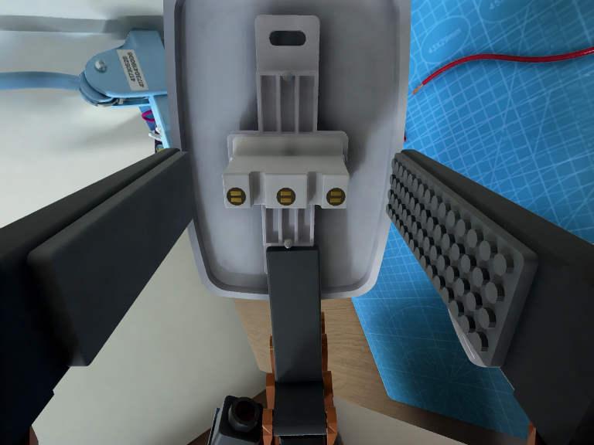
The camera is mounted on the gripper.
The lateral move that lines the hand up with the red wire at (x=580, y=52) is 18 cm to the right.
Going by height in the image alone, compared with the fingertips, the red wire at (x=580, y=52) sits higher.
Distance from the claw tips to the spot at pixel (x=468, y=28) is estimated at 24 cm.
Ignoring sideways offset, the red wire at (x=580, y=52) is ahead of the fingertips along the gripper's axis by 13 cm.
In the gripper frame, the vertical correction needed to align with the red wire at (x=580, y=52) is 4 cm up.
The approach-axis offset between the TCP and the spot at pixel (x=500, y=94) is 17 cm.
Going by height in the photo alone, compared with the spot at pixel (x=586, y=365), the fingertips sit higher.
